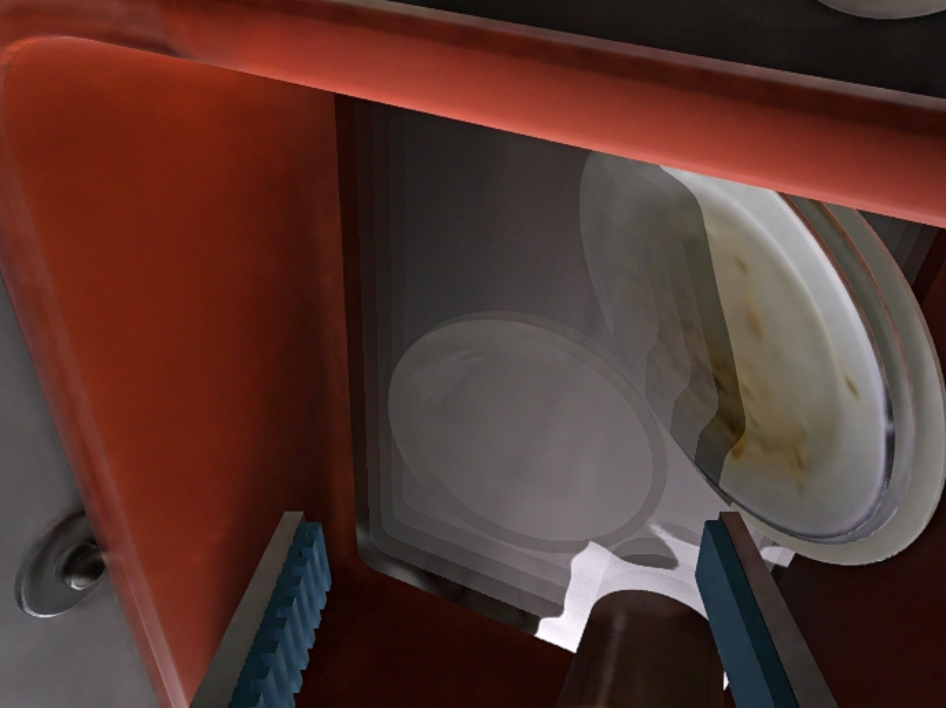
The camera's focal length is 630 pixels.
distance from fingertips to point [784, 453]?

28.6 centimetres.

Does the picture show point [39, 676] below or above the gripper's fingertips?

Below.

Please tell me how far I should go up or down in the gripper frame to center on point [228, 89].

5.1 centimetres up.

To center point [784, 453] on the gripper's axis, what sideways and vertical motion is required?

15.7 centimetres to the right, then 13.8 centimetres down.

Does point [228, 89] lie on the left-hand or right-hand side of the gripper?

Left.

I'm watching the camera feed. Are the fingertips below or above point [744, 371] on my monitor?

Below.

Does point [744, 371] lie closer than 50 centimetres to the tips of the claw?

Yes.

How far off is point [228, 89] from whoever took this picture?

32.0 centimetres.

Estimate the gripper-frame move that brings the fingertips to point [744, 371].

13.7 centimetres to the right, then 10.1 centimetres down, then 22.4 centimetres forward.

